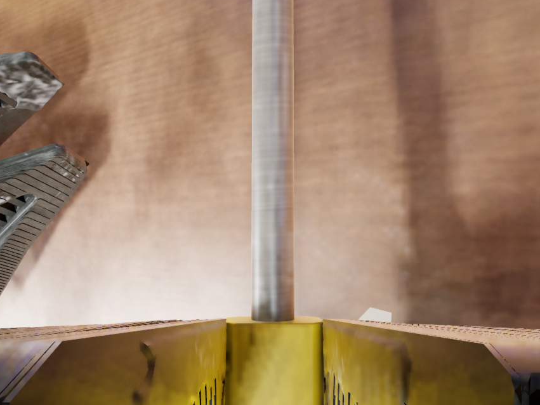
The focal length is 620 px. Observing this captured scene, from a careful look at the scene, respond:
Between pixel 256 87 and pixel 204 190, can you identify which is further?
pixel 204 190

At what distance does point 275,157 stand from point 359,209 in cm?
2.3

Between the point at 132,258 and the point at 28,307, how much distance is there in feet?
0.212

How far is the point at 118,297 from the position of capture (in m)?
0.171

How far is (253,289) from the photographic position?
10.0cm

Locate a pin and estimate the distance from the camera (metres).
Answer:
(275, 338), 0.096 metres

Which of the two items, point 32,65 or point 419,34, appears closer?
point 419,34

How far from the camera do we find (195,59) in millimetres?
150

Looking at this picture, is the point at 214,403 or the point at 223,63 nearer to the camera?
the point at 214,403

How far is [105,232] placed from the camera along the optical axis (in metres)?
0.177

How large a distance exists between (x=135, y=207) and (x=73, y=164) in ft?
0.066

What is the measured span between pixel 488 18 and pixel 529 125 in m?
0.019

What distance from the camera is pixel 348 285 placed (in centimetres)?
11.5

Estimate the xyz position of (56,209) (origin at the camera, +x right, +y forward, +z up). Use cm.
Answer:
(-5.7, 16.7, -0.2)

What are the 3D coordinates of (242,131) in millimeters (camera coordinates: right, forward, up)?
(-6, 138, 16)

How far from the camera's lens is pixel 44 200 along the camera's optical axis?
16.1cm

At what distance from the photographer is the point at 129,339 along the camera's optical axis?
42 mm

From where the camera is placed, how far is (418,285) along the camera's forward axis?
10.5cm
